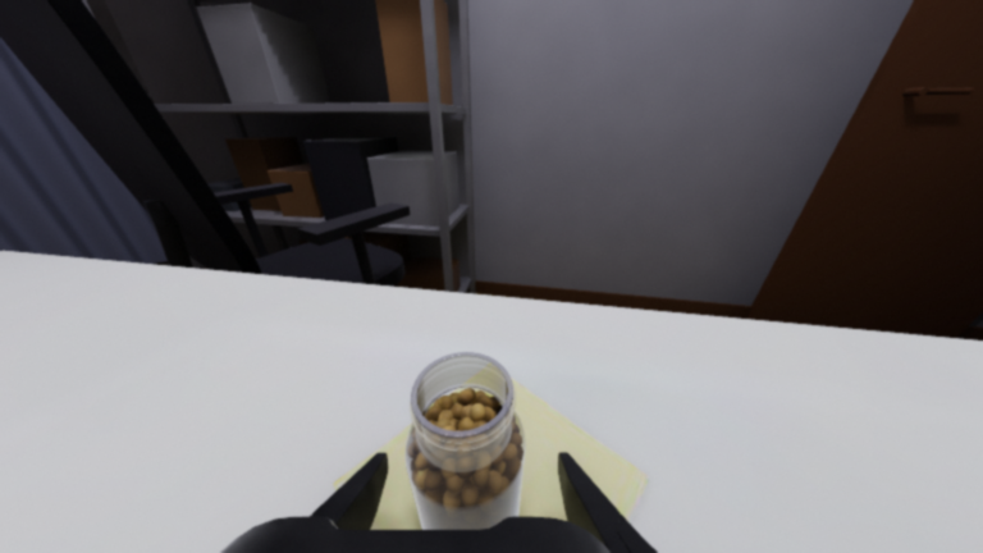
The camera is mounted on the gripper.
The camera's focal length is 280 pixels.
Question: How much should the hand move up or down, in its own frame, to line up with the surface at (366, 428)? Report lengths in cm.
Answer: down by 2.1

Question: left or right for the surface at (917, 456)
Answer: right

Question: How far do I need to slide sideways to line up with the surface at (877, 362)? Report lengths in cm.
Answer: right by 31.9

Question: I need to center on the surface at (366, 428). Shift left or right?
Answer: left

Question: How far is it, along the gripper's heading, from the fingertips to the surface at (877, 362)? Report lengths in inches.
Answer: 4.0

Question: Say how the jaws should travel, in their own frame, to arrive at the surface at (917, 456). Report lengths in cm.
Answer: right by 25.5; down by 2.7; forward by 3.1

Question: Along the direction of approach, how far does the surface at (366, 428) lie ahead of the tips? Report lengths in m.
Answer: 0.046

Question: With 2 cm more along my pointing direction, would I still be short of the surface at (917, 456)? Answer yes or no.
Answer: Yes

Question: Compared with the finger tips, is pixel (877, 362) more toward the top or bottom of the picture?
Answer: Top

